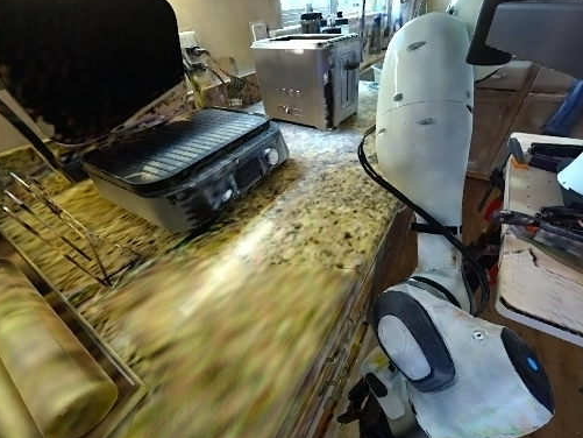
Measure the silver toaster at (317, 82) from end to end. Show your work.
Physical size ≈ 27.7 cm
Opposite edges: (258, 82), (359, 82)
Size in the image = 359 − 258 = 101 px
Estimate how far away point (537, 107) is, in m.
1.410
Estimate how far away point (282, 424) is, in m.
0.193
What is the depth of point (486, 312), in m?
1.130
